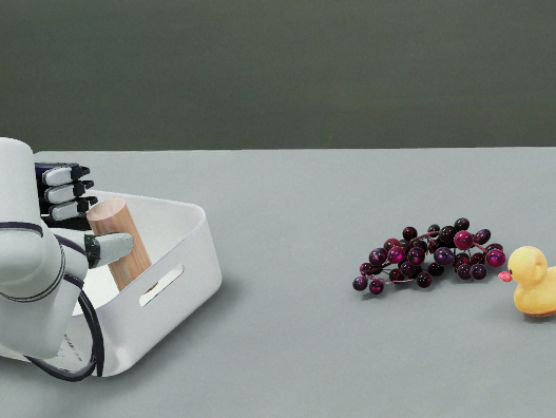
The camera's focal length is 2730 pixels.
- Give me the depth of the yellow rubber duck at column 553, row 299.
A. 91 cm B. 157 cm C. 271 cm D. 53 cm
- C
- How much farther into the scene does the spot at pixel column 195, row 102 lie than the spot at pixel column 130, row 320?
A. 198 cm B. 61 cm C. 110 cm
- B
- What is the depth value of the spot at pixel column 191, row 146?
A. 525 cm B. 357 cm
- B
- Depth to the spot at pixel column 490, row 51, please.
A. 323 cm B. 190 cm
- A
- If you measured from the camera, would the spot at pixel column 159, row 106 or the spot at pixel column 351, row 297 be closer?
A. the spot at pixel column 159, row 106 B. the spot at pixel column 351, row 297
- B
